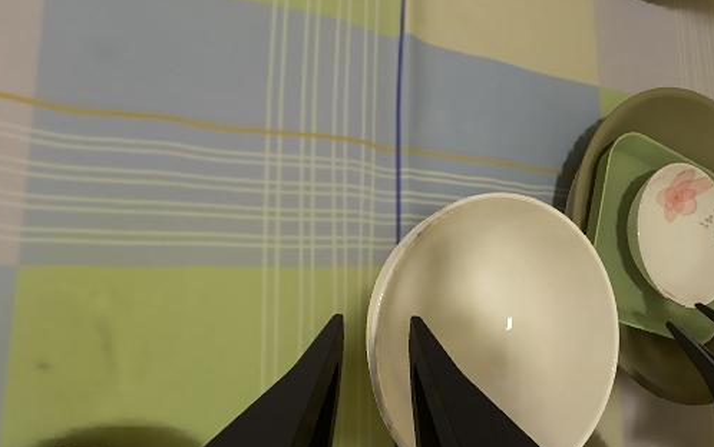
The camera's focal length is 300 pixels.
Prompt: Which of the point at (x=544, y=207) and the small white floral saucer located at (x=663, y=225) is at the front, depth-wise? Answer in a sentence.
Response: The point at (x=544, y=207) is nearer.

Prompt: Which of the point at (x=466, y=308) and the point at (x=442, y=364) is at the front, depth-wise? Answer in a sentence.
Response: The point at (x=442, y=364) is nearer.

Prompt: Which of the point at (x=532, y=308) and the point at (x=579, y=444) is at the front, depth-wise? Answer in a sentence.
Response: The point at (x=579, y=444) is nearer.

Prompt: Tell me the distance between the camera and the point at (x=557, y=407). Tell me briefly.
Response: Somewhere near 14 centimeters.

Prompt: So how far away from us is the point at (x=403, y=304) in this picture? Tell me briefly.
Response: Estimated at 17 centimeters.

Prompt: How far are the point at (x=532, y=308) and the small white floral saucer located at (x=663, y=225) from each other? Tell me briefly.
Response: Around 14 centimeters.

